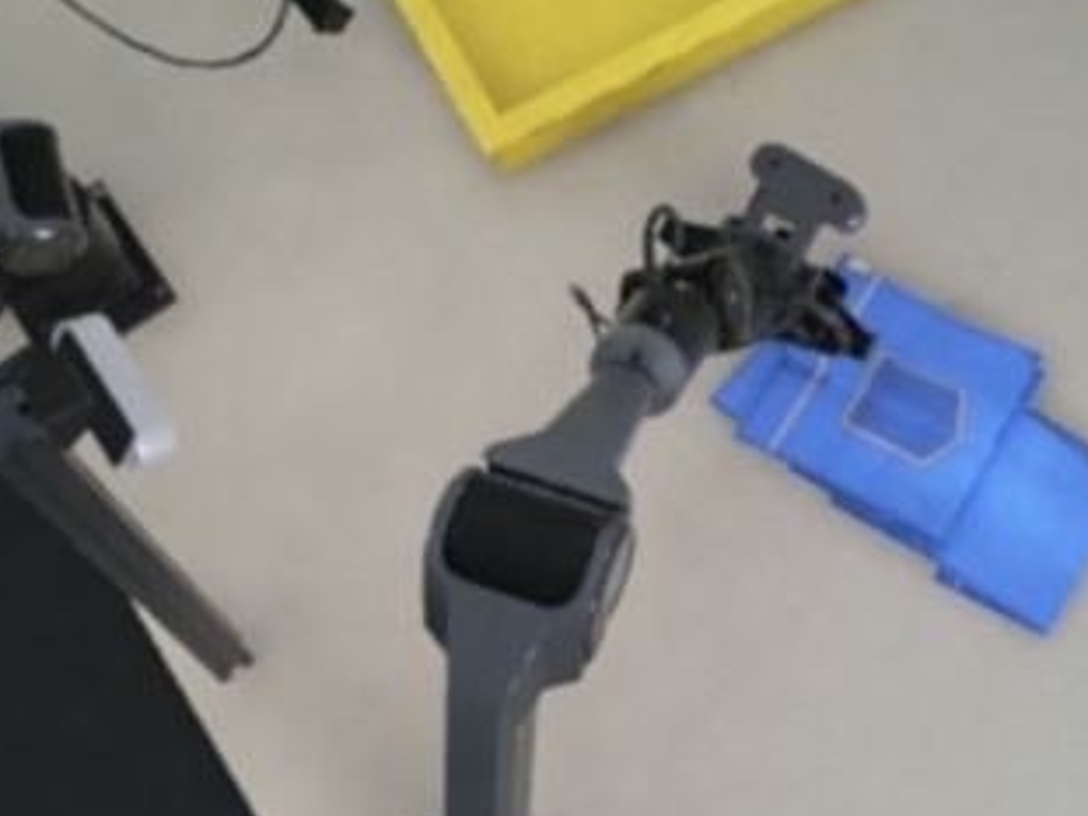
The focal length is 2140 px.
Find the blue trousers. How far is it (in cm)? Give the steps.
Location: (970, 492)
Opposite edges: (871, 526), (1006, 336)
Size in the image = √((1006 - 871)² + (526 - 336)²) = 233 px
Actual size ≈ 16.5 cm
Depth = focal length · actual size / size in the image = 2140 · 16.5 / 233 = 151.5 cm
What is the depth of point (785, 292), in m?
1.33
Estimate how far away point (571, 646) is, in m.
1.08
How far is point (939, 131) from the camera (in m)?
1.58
